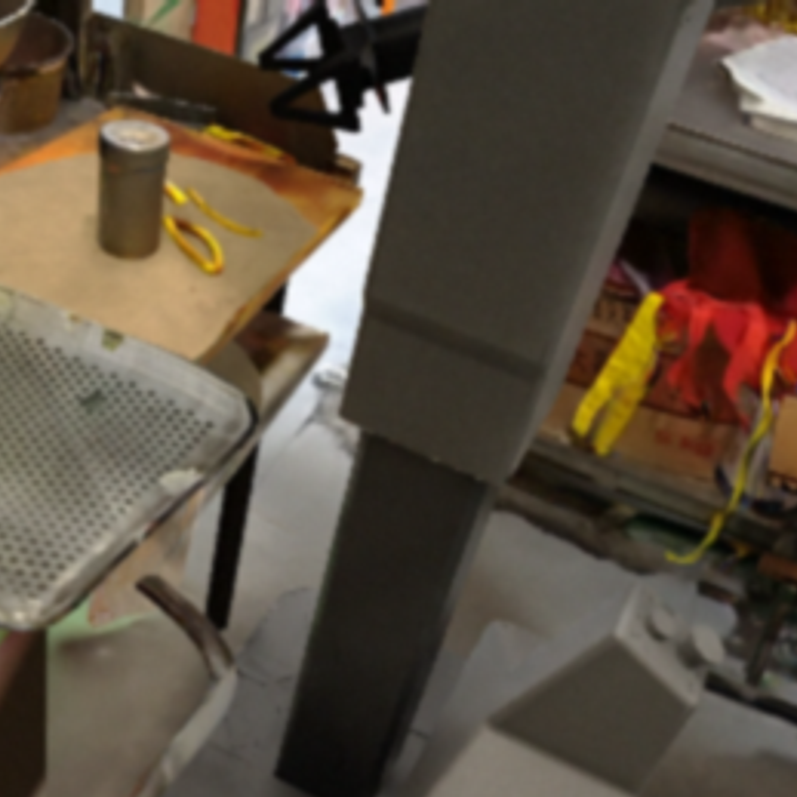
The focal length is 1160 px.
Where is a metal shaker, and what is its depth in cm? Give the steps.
Location: (121, 152)
Endpoints: (130, 260), (134, 120)
Apparent size = √((134 - 130)² + (260 - 120)²) = 140 px
Actual size ≈ 12.7 cm
Distance = focal length × actual size / apparent size = 1160 × 12.7 / 140 = 105.2 cm
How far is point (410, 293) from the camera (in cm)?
87.7
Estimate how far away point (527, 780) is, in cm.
116.8
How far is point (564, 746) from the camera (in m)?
1.155
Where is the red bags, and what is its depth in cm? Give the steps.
Location: (736, 269)
Endpoints: (740, 209), (763, 395)
Apparent size = √((763 - 740)² + (395 - 209)²) = 187 px
Actual size ≈ 29.8 cm
Distance = focal length × actual size / apparent size = 1160 × 29.8 / 187 = 184.9 cm
